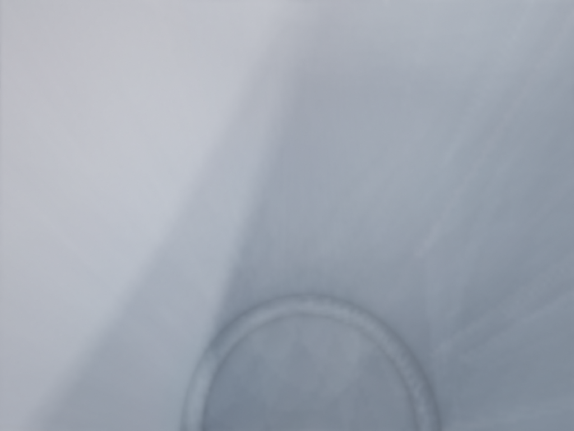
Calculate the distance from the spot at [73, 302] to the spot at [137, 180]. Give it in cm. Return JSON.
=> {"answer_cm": 1.9}
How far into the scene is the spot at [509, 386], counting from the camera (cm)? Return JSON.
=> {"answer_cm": 6.4}
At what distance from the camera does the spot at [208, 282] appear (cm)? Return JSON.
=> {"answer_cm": 8.2}
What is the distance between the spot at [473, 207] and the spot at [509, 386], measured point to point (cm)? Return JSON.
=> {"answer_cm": 3.2}
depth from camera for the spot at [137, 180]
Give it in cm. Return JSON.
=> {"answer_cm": 5.4}
